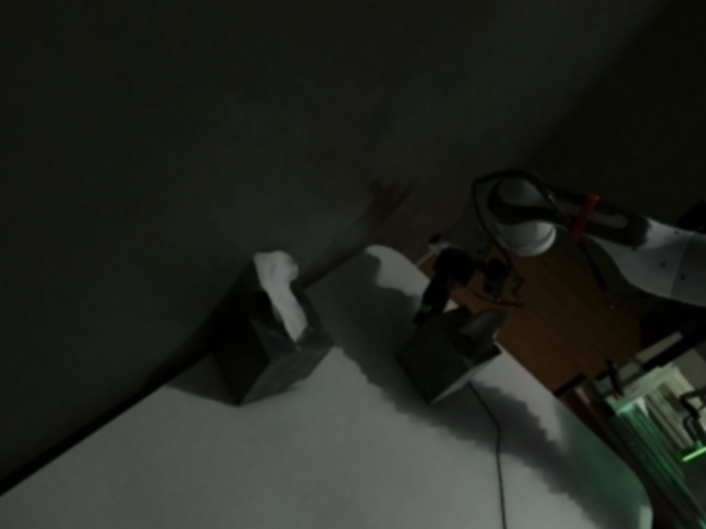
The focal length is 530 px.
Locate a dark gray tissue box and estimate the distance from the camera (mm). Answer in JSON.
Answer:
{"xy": [238, 353], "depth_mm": 737}

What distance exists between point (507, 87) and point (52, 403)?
986mm

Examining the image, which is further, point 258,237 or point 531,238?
point 531,238

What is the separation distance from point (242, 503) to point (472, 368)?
41.2cm

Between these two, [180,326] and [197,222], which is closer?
[197,222]

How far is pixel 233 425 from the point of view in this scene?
2.412 ft

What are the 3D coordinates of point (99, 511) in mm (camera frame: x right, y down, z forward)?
(-280, 273, 588)

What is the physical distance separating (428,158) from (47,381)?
763 millimetres

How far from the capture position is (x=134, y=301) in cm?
51.4

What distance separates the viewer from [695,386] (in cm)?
150.1

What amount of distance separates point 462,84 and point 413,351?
45.5 cm

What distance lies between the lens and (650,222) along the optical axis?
32.19 inches

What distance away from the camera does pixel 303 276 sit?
975mm

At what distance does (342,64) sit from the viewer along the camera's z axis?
1.574 ft

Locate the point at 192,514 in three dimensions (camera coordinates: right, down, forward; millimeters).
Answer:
(-191, 298, 632)

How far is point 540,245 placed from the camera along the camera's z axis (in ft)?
3.148

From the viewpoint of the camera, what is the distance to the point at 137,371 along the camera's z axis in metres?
0.667

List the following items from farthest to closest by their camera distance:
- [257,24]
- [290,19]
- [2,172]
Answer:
[290,19]
[257,24]
[2,172]
